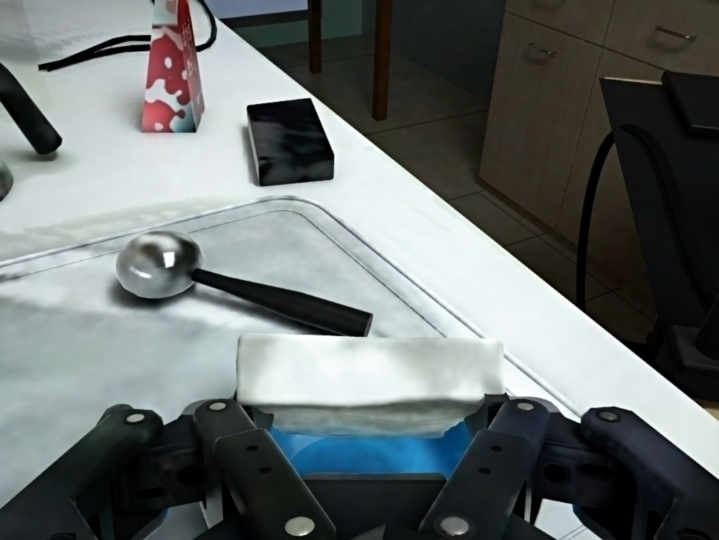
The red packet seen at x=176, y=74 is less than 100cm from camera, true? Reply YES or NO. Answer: YES
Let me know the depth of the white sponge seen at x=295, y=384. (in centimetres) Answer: 15.7
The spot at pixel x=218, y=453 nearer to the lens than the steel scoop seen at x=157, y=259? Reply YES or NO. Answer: YES
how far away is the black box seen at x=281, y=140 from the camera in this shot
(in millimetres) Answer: 539
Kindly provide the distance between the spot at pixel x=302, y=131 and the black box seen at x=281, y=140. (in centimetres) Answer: 2.5
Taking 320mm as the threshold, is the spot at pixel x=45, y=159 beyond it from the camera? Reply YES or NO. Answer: YES
